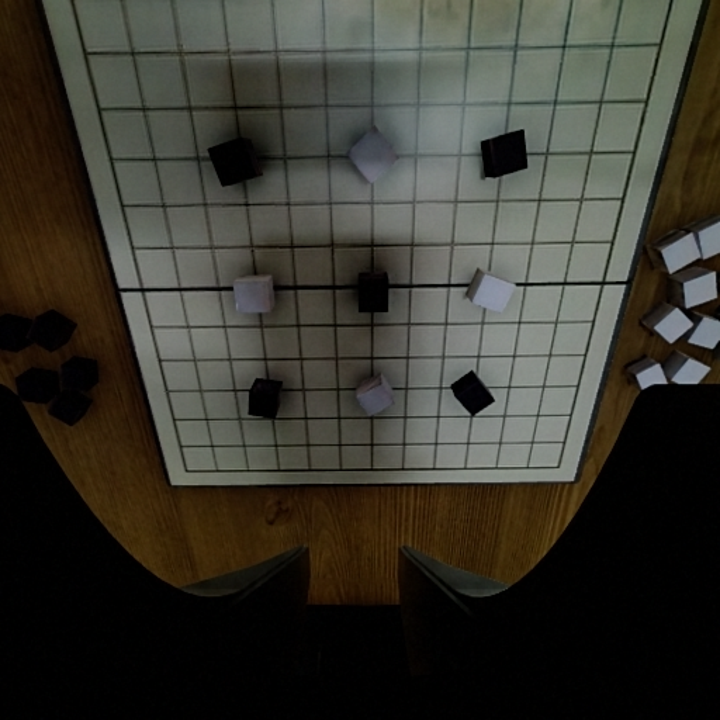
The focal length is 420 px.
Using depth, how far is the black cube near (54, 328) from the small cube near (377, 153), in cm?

14.1

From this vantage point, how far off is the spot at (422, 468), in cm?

18.8

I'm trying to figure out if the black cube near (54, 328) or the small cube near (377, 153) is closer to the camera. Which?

small cube

